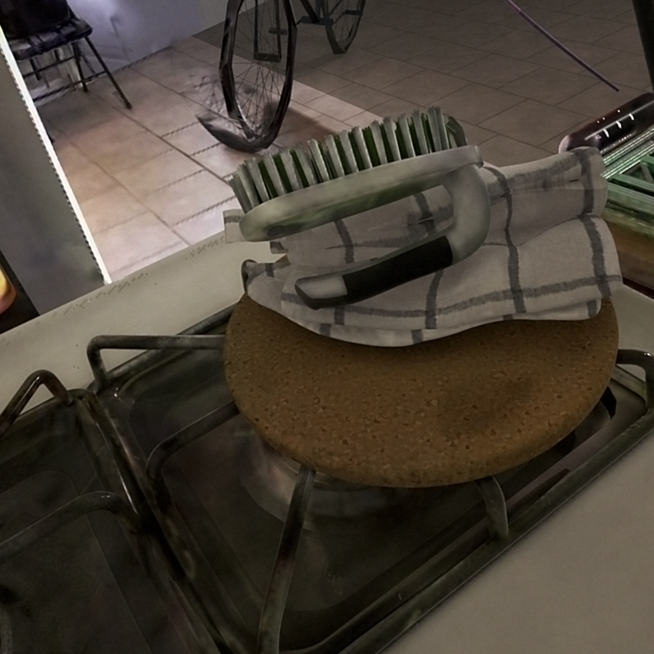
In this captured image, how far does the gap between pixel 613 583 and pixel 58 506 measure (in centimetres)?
26.1

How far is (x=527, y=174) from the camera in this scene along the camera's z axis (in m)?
0.286

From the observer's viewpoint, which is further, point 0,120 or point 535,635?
point 0,120

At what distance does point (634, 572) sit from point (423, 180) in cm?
17.5

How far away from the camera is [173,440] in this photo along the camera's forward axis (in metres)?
0.280

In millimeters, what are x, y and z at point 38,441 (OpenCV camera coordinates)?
(-158, 63, 357)

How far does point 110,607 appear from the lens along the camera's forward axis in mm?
285

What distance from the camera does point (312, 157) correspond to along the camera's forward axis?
0.277 m

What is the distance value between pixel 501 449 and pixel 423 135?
130 mm

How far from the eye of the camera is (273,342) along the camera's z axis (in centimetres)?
30.5

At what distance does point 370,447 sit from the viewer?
25.0 centimetres

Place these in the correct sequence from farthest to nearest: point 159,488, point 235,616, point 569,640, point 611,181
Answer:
1. point 611,181
2. point 159,488
3. point 235,616
4. point 569,640

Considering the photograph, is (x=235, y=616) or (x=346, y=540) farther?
(x=346, y=540)

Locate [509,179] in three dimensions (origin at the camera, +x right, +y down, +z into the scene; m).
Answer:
(0.081, -0.065, 0.287)

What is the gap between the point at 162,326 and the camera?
408 millimetres

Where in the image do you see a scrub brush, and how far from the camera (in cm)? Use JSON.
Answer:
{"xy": [382, 162], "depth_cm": 26.4}

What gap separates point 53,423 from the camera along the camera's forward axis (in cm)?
35.8

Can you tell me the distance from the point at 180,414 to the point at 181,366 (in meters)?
0.032
